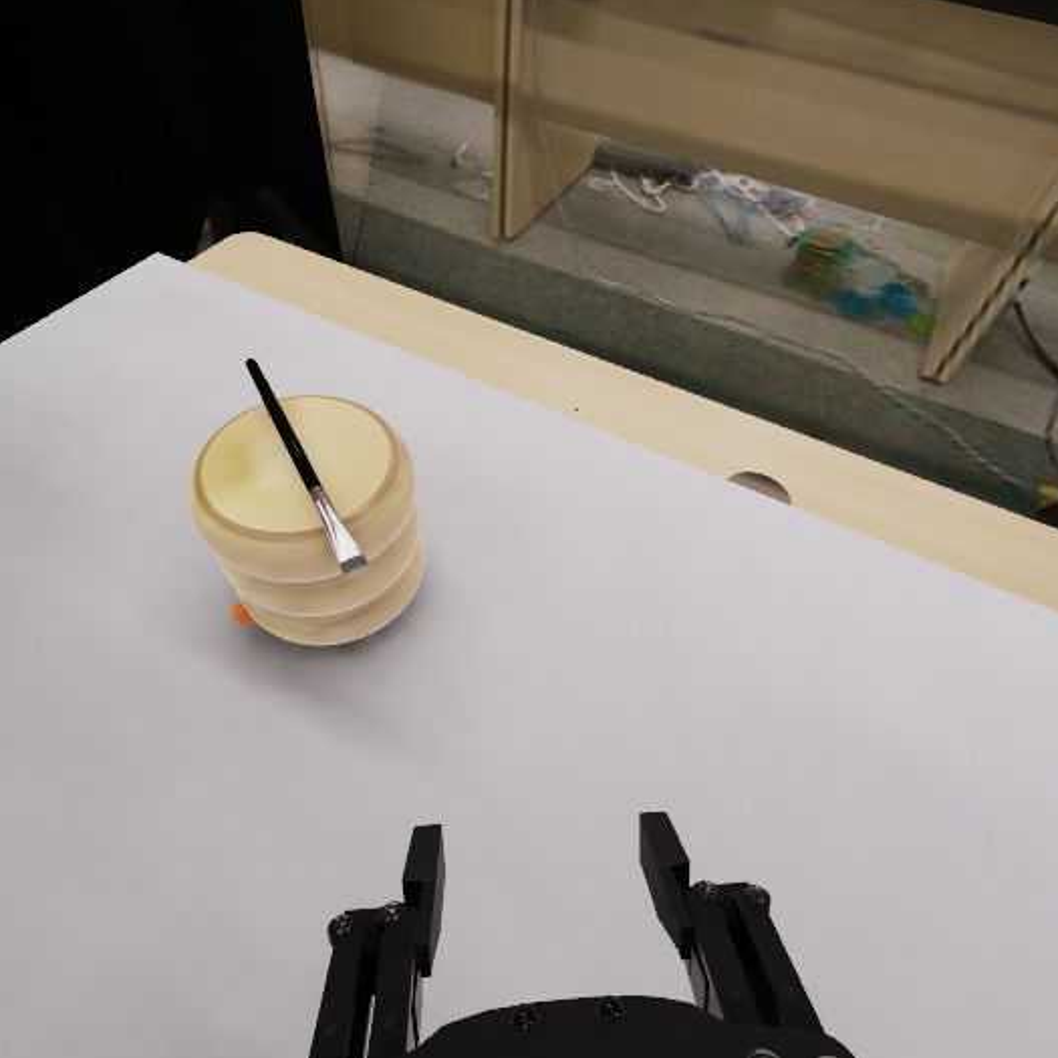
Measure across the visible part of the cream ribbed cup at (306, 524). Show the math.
Real size: about 12.6 cm
Opposite edges: (290, 397), (321, 644)
Apparent size = sqrt((321 - 290)^2 + (644 - 397)^2) = 249 px
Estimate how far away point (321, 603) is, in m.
0.302
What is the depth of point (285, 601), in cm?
30.0
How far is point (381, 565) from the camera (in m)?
0.309
